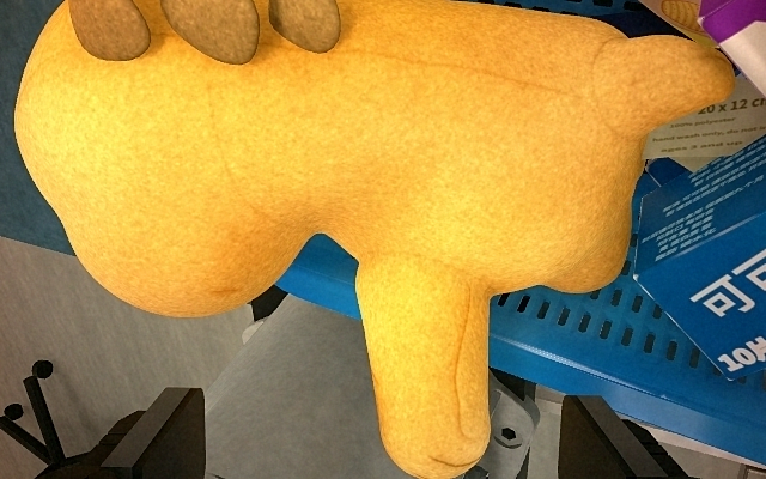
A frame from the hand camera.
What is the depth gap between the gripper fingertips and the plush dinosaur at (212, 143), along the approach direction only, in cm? Roughly 4.3 cm.
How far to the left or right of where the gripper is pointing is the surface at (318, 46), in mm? Left by 16 mm.
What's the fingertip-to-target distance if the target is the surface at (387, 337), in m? Roughly 0.059 m.
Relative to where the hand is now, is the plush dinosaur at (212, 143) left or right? Left.
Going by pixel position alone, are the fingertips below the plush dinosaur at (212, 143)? Yes.
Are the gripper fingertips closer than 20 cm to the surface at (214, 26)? Yes.
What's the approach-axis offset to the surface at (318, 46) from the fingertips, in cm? Roughly 4.4 cm.
